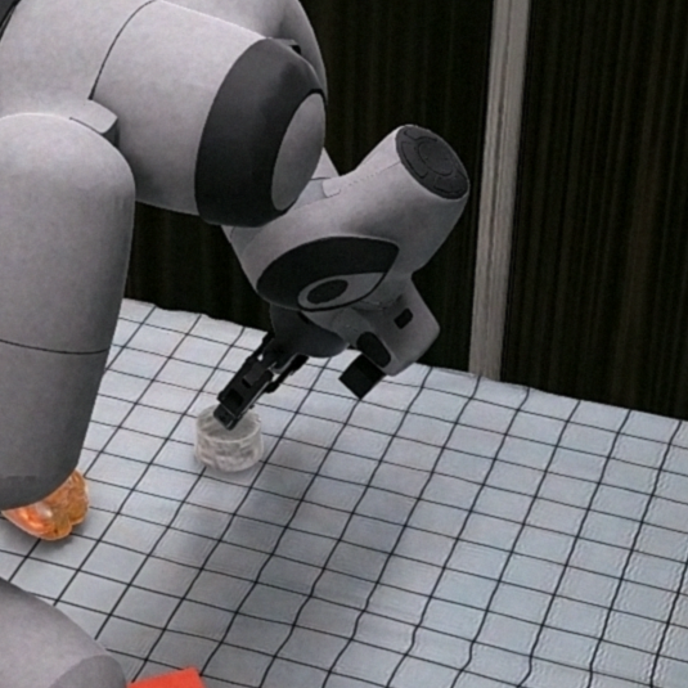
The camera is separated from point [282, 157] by 1.1 m.
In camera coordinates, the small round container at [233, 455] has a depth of 1.8 m.
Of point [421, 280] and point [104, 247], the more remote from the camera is point [421, 280].
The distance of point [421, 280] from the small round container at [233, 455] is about 0.8 m.
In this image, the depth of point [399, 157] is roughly 1.5 m.
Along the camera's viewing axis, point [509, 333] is 2.6 m out.
